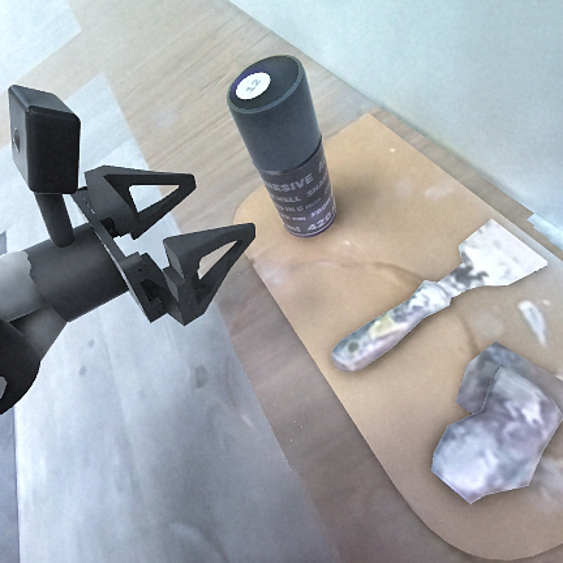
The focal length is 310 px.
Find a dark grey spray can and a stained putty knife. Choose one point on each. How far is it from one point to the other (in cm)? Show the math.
Dark grey spray can: at (299, 184), depth ≈ 27.7 cm
Stained putty knife: at (491, 263), depth ≈ 27.6 cm
Difference across the image ≈ 18.4 cm
Depth difference = 27.7 − 27.6 = 0.1 cm
Distance = √(difference across the image² + depth difference²) = √(18.4² + 0.1²) = 18.4 cm
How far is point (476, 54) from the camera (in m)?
0.25
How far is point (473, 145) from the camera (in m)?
0.30
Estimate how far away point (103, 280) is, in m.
0.21
